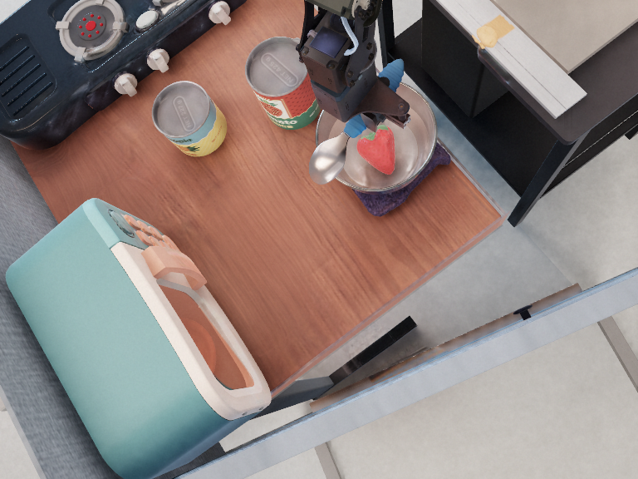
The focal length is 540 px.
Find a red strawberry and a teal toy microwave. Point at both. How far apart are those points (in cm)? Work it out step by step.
Red strawberry: at (382, 156), depth ≈ 53.3 cm
Teal toy microwave: at (109, 307), depth ≈ 43.2 cm
Difference in the image plane ≈ 26.9 cm
Depth difference = 53.3 - 43.2 = 10.1 cm
Straight-line distance = sqrt(difference in the image plane^2 + depth difference^2) = sqrt(26.9^2 + 10.1^2) = 28.7 cm
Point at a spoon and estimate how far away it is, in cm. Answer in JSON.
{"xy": [327, 170], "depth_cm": 49.0}
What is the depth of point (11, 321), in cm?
44.1
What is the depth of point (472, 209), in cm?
55.1
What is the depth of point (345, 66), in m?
0.366
